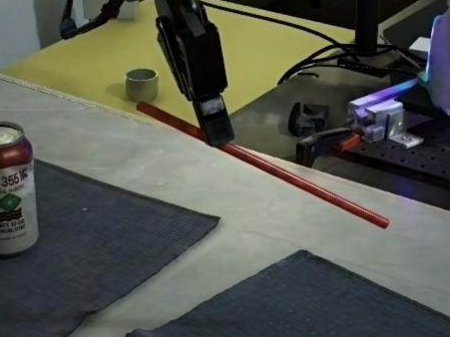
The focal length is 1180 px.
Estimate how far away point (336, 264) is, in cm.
112.1
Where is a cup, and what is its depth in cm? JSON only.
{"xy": [136, 83], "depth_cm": 219.4}
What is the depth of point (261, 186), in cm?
127.0
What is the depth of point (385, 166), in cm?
133.6
